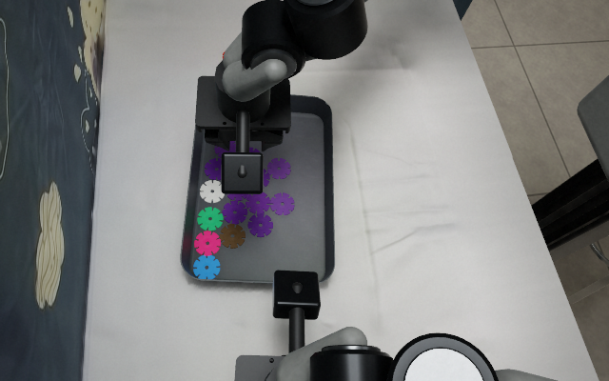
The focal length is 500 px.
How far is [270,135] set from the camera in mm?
549

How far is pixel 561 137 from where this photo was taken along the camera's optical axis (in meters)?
1.718

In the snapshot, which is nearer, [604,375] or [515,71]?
[604,375]

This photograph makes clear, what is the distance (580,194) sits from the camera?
89.0cm

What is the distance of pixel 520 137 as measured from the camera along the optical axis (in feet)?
5.559

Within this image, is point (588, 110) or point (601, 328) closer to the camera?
point (588, 110)

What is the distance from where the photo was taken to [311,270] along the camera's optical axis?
0.628 m

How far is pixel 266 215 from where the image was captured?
64.8 cm

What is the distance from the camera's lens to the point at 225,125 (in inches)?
20.73

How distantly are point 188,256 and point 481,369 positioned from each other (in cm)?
40.4

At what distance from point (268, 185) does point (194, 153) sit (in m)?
0.106

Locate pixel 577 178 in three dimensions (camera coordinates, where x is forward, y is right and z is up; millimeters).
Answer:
(875, 481, 21)

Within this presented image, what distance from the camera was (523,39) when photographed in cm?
188.9

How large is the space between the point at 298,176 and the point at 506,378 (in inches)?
16.87

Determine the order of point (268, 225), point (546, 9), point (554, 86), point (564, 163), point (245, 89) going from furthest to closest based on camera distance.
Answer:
1. point (546, 9)
2. point (554, 86)
3. point (564, 163)
4. point (268, 225)
5. point (245, 89)

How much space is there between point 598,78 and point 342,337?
1926 mm

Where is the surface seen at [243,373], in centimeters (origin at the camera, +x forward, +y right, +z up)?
(42.5, -5.3, -15.7)
